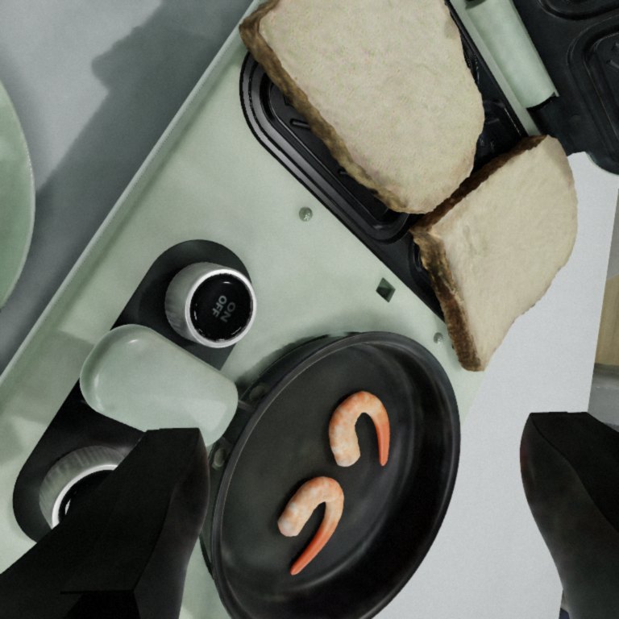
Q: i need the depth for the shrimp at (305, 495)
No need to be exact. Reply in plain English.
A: The depth is 27 cm.
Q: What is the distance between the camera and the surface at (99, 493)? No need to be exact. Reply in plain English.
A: The depth is 10 cm.
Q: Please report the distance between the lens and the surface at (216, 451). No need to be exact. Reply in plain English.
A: I'd say 23 cm.
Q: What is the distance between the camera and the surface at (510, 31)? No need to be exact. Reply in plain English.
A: Roughly 29 cm.
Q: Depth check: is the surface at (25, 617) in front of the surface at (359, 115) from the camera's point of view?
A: yes
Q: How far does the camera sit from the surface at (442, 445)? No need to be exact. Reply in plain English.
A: 31 cm from the camera.
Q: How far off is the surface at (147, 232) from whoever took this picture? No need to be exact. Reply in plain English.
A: The camera is 20 cm from the surface at (147, 232).
